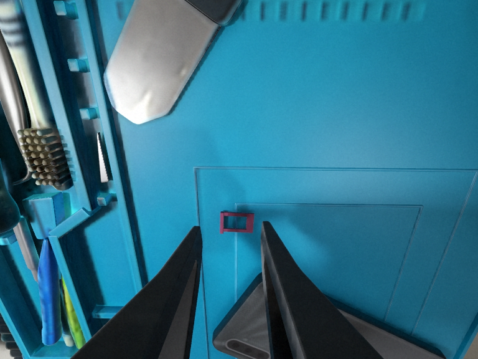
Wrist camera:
The gap from the gripper tips to the pink sim tray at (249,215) is around 19 millimeters.
The forward distance from the fingertips along the tool axis to the blade at (103,164) is 24 millimeters.
The gap between the jaw tips and pixel (471,177) is about 127 millimeters.
The side offset from the fingertips to the blade at (103,164) works out to 64 millimeters left.
The side offset from the fingertips to pixel (118,209) works out to 64 millimeters left.
The straight-line distance between the gripper tips and pixel (465,102) is 124 millimeters.
